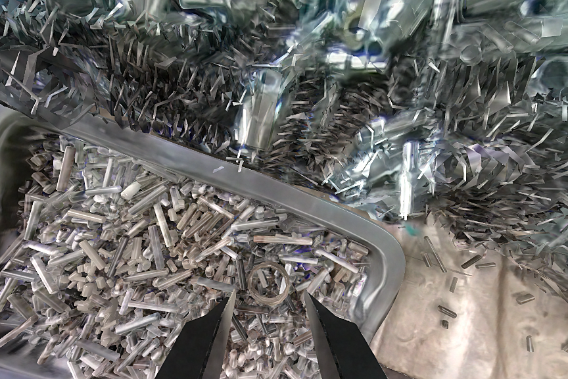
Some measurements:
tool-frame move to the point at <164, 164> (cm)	left 6.0, then up 6.6, then forward 1.7
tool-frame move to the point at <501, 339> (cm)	right 17.2, then down 6.1, then forward 4.4
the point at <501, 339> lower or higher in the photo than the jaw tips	lower
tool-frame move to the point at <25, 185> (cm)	left 15.3, then up 5.4, then forward 2.8
